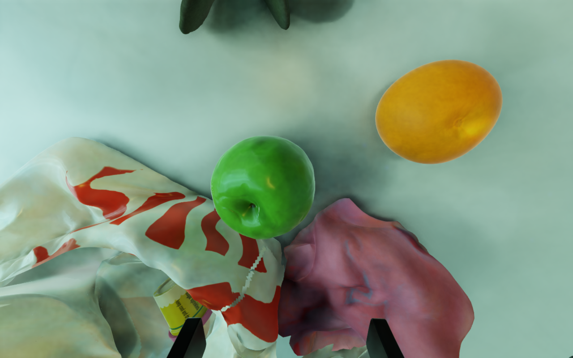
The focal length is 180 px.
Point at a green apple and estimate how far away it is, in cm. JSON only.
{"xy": [260, 199], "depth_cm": 11.0}
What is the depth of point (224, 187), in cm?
11.5
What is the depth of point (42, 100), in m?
0.164
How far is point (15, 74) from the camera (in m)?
0.157
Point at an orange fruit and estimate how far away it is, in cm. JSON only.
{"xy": [419, 129], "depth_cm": 11.9}
